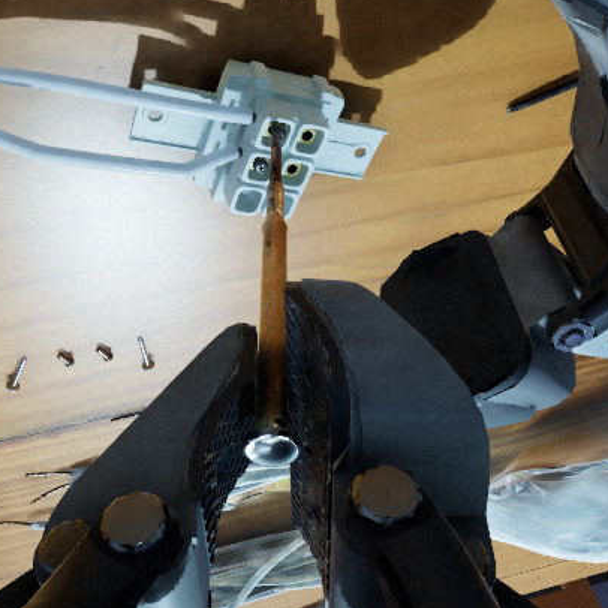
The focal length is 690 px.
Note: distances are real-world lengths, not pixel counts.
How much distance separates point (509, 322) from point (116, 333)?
16.2cm

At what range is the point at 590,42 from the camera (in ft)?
0.456

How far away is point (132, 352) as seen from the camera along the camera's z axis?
0.285 meters

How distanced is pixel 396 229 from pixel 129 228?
10.2 cm

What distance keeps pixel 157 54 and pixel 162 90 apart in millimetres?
11

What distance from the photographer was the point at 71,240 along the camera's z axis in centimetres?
23.3

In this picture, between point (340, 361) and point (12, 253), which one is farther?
point (12, 253)

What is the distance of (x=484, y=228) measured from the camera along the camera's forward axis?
11.16 inches

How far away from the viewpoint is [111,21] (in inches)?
7.13

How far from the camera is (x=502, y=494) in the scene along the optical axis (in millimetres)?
403

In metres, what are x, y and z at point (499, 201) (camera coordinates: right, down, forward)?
(0.076, -0.040, 0.274)

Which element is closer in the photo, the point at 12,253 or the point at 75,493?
the point at 75,493

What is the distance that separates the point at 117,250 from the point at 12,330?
55 mm

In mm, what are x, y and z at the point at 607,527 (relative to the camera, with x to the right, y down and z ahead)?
(159, 118, 375)

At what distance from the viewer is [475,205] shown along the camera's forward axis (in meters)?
0.272

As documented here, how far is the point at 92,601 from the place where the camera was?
2.91 inches
